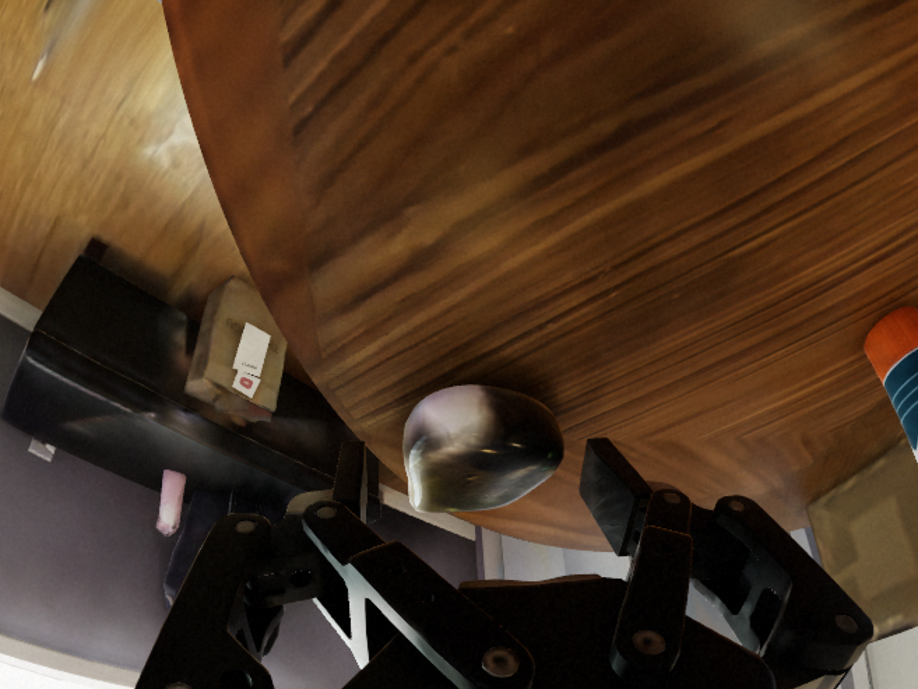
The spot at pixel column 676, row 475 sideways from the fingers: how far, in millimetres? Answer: Just about 107mm right.
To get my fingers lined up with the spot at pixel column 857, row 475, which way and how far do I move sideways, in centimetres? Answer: My estimate is 26.8cm right.
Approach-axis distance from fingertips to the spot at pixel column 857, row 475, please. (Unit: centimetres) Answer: Still 3.7cm.
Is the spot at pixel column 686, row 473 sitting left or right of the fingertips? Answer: Looks like right.
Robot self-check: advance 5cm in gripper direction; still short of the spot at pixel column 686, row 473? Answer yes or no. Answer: No.
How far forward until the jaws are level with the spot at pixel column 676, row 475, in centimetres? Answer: 3.2cm forward.
